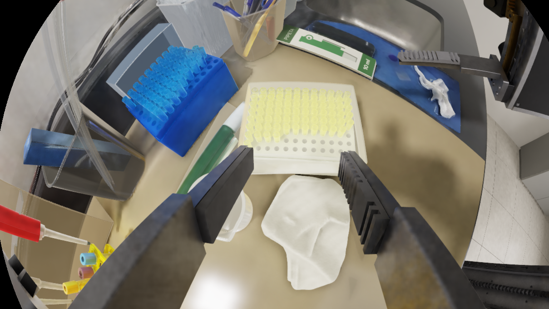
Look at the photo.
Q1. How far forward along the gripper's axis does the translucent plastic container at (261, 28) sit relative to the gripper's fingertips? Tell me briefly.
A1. About 21.4 centimeters along the axis.

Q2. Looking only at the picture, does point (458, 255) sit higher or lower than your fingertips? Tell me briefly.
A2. Point (458, 255) is lower in the picture.

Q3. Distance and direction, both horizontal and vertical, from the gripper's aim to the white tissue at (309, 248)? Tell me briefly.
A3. Shift it 1.3 centimeters to the right and 12.4 centimeters down.

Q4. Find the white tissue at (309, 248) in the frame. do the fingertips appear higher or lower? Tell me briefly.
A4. The fingertips are higher in the frame.

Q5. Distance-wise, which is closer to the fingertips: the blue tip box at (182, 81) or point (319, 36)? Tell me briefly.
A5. closer: the blue tip box at (182, 81)

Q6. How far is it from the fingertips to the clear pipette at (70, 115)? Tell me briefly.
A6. Around 22.2 centimeters to the clear pipette at (70, 115).

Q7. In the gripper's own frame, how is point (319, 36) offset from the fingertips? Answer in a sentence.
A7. It's 3.0 centimeters to the right, 13.2 centimeters up and 27.3 centimeters forward in the gripper's frame.

